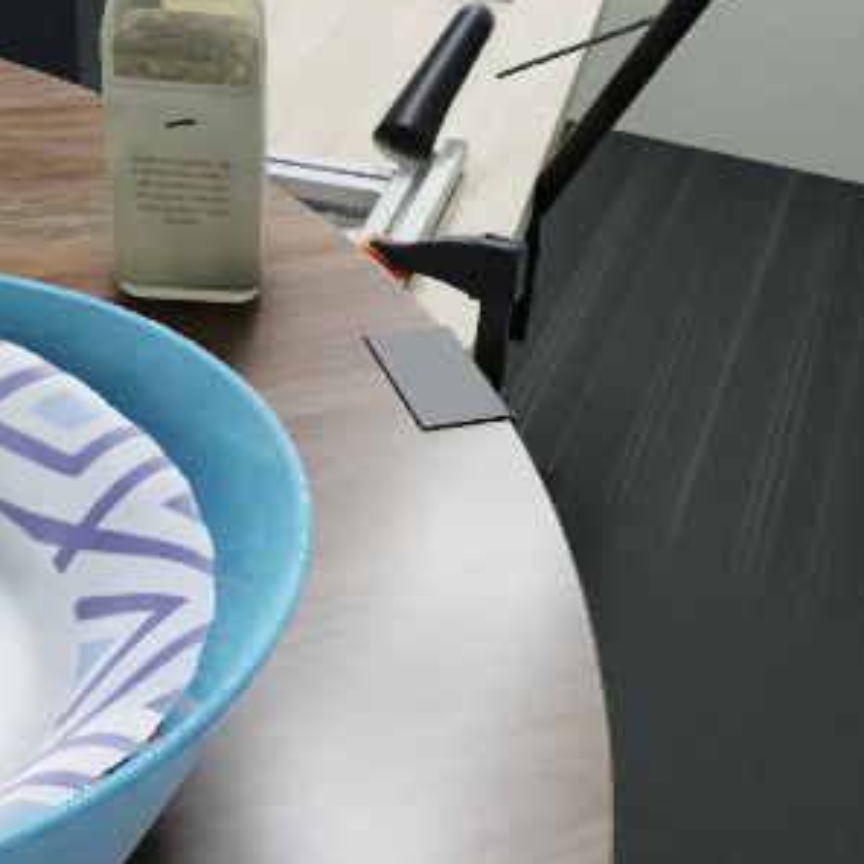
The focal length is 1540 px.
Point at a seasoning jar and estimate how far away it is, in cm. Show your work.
Pixel: (178, 196)
Endpoints: (105, 133), (267, 133)
Size in pixels = 267 - 105 = 162 px
Physical size ~ 4.4 cm
Distance = focal length * physical size / size in pixels = 1540 * 4.4 / 162 = 41.8 cm
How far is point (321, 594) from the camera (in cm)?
36.1
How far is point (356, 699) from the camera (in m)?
0.335
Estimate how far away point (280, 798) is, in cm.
31.0
